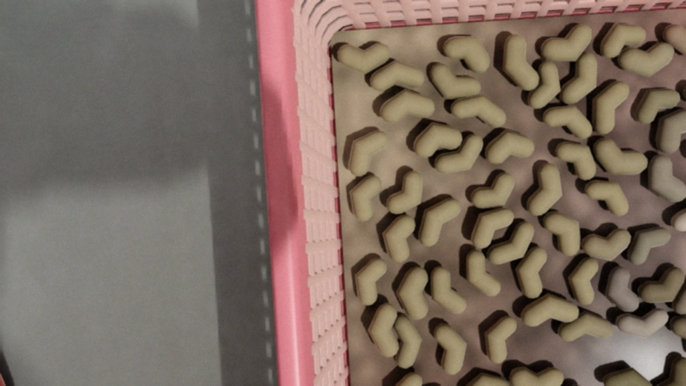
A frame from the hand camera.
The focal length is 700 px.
Based on this photo, what's the distance between the surface at (x=238, y=216) and the surface at (x=638, y=307)?
(A) 22.9 cm
(B) 15.7 cm
=> (B)
How far is the surface at (x=309, y=88) from me, looking through this camera?
(A) 13.2 cm
(B) 39.4 cm
(C) 22.8 cm
=> (C)
Is the surface at (x=565, y=222) out past 10 cm from the camera?
(A) No
(B) Yes
=> (B)
What distance is the surface at (x=323, y=169) from the camera at?
(A) 24.6 cm
(B) 15.2 cm
(C) 9.5 cm
=> (A)
